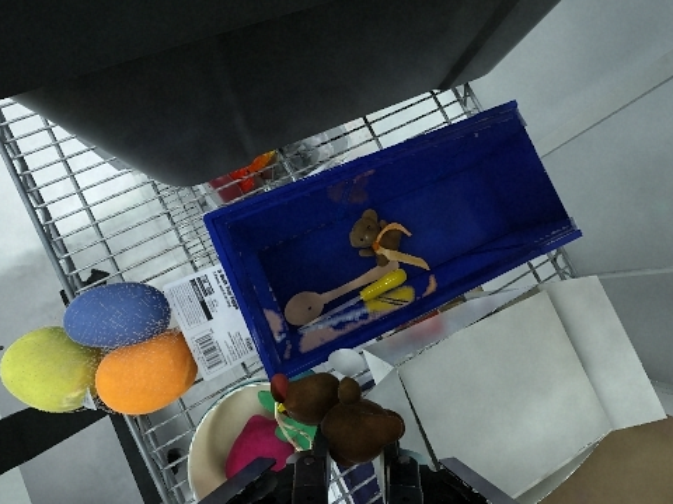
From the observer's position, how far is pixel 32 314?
1.03 metres

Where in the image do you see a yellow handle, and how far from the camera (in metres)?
(398, 275), 0.367 metres

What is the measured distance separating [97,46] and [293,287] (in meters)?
0.27

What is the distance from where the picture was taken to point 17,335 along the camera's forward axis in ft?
3.32

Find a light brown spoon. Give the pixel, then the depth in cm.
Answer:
(296, 315), 36.9 cm

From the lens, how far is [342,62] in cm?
28.1

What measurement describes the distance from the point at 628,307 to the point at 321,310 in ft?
3.95

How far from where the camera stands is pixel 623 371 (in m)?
0.25

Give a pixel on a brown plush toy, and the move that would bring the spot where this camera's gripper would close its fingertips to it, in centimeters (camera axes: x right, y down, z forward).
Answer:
(347, 408), offset (-0.5, -2.5, -1.7)

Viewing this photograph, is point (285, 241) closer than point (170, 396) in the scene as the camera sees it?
No

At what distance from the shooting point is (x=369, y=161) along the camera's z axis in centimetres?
27.6

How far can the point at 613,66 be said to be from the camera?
2.609ft

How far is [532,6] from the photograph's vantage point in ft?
1.02

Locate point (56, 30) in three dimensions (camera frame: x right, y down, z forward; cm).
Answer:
(-9.8, -7.8, 12.5)

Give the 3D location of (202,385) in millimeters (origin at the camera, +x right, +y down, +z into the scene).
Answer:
(-395, 398, 1043)

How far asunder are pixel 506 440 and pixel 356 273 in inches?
8.19

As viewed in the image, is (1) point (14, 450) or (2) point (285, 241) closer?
(2) point (285, 241)

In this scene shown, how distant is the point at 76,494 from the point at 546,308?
4.180 feet

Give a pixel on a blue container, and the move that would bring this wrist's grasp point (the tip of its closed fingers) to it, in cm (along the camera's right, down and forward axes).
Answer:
(452, 216), offset (13.1, -14.8, 22.2)

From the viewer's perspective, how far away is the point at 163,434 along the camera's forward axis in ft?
3.32

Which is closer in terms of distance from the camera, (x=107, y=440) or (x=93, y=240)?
(x=107, y=440)
